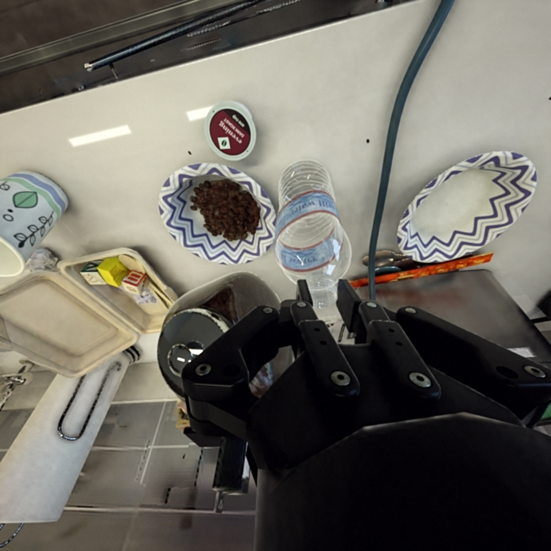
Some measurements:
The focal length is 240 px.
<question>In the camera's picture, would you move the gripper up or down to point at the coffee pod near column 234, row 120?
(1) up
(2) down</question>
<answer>1</answer>
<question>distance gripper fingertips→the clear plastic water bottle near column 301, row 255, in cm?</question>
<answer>3 centimetres</answer>
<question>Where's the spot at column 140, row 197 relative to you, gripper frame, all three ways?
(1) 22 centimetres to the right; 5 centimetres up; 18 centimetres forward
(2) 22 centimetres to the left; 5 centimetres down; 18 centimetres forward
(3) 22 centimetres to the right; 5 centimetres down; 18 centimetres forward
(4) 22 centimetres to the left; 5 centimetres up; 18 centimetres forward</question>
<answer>4</answer>
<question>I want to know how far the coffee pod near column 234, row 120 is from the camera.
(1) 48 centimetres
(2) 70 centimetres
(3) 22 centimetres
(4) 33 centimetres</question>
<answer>3</answer>
